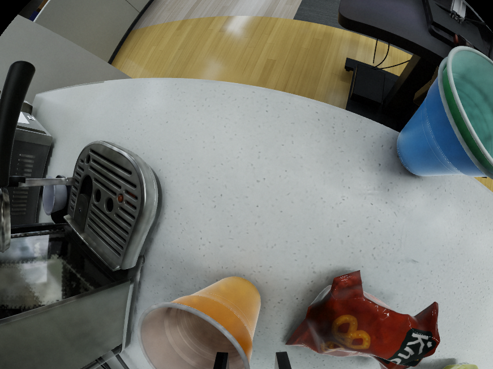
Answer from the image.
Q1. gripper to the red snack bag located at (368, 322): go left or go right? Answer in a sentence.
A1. Horizontally, the red snack bag located at (368, 322) is offset from the gripper to the right.

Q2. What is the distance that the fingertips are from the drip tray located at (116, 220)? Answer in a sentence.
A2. Distance from the claw tips to the drip tray located at (116, 220) is estimated at 0.217 meters.

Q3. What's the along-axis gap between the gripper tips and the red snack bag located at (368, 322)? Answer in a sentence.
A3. The approach-axis offset between the TCP and the red snack bag located at (368, 322) is 0.030 meters.

